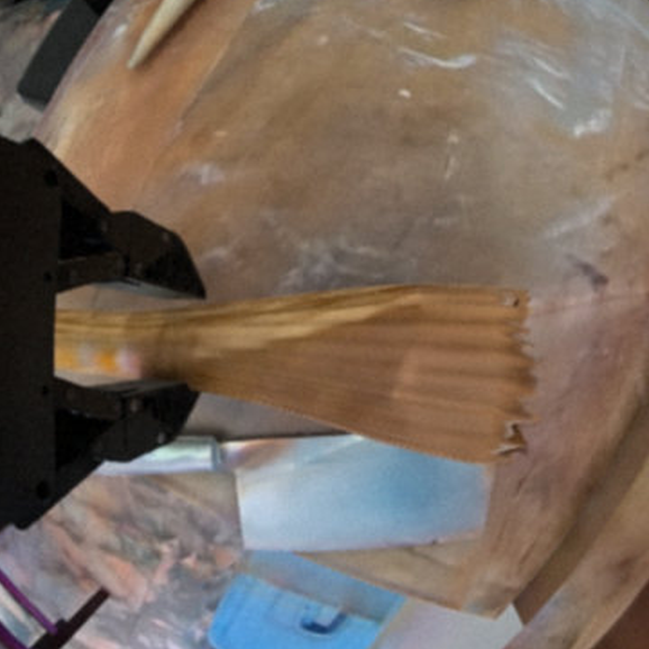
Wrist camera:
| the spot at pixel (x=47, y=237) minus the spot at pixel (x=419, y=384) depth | -6.1 cm |
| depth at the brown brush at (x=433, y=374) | 12.7 cm |
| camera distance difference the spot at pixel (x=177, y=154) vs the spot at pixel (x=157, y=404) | 9.2 cm |
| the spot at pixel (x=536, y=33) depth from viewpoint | 21.8 cm |
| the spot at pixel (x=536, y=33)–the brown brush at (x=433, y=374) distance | 28.3 cm |
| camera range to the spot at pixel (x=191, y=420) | 24.9 cm |
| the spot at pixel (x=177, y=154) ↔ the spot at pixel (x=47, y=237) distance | 19.5 cm |
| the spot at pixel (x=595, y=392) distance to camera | 23.8 cm |
